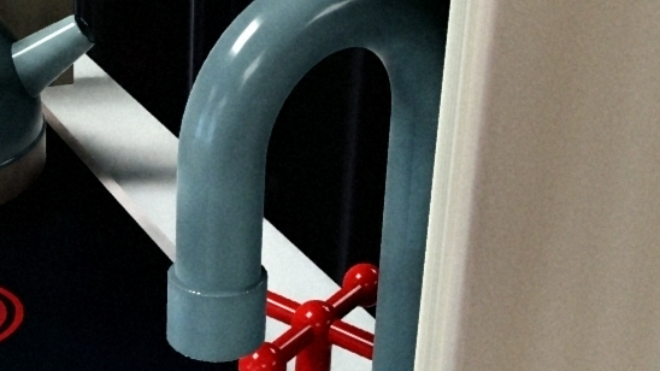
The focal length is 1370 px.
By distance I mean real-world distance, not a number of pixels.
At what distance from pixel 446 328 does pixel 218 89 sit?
98mm

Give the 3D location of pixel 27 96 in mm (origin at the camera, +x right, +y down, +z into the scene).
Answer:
(-119, -35, 535)

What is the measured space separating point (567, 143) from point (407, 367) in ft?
0.514

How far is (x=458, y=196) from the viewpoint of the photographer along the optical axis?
159 mm

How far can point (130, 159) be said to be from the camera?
589mm

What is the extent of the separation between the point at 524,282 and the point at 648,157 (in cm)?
2.2

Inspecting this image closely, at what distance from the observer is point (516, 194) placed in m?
0.159

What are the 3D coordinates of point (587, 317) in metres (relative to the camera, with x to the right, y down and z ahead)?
(0.032, 0.016, 0.173)

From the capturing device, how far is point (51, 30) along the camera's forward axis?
1.749ft

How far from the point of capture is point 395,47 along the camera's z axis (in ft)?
0.892

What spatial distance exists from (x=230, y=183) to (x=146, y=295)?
22.9 cm

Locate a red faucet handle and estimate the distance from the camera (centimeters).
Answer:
(317,341), 35.2 centimeters

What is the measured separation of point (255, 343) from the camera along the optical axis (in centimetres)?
27.0

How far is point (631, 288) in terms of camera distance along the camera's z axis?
0.575 feet

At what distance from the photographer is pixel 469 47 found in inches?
5.99
